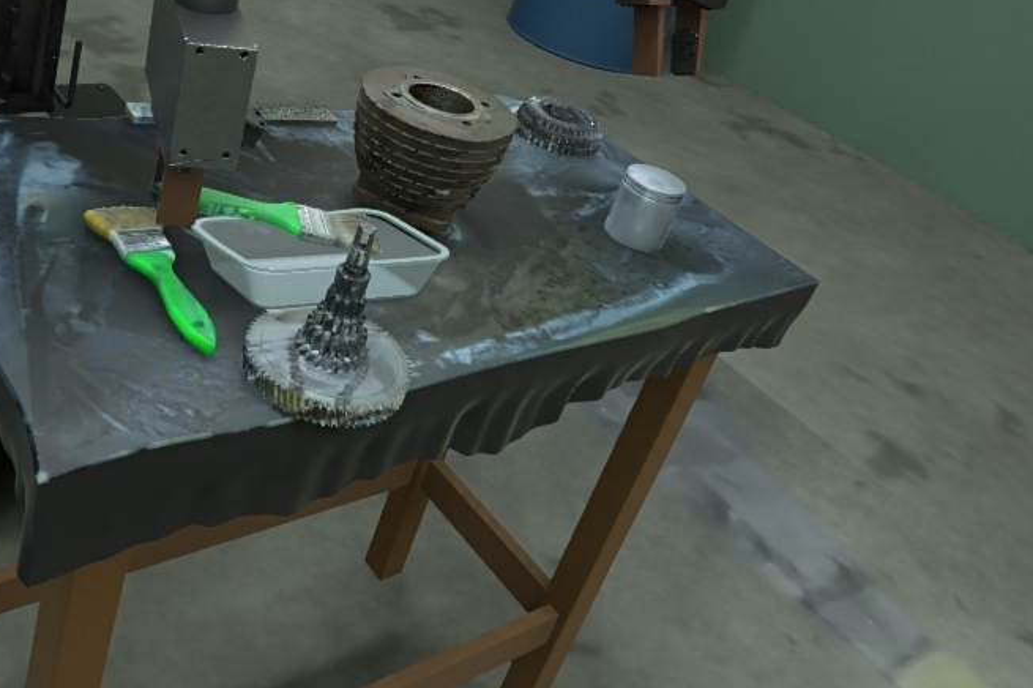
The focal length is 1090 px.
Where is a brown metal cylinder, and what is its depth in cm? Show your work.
Pixel: (409, 147)
Endpoints: (354, 116), (490, 178)
Size in the image = √((490 - 354)² + (178 - 116)²) = 149 px
Real size ≈ 12.1 cm
Depth = focal length × real size / size in the image = 1090 × 12.1 / 149 = 88.5 cm
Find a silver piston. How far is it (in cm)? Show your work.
Pixel: (647, 220)
Endpoints: (628, 246), (661, 169)
Size in the image = √((661 - 628)² + (246 - 169)²) = 84 px
Real size ≈ 7.8 cm
Depth = focal length × real size / size in the image = 1090 × 7.8 / 84 = 101.2 cm
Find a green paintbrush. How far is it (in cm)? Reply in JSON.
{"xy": [220, 204], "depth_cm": 77.4}
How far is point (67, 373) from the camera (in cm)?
65.6
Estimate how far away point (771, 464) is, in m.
1.995
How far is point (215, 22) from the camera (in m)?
0.677
